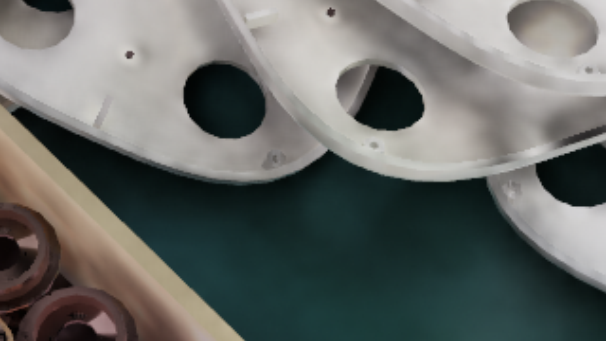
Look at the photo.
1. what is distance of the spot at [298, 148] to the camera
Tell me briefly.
Somewhere near 34 cm.
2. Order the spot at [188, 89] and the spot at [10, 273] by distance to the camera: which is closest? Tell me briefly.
Should be the spot at [10, 273].
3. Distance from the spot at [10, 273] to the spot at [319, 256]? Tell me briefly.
My estimate is 9 cm.
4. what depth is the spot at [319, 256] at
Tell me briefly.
Depth: 33 cm.
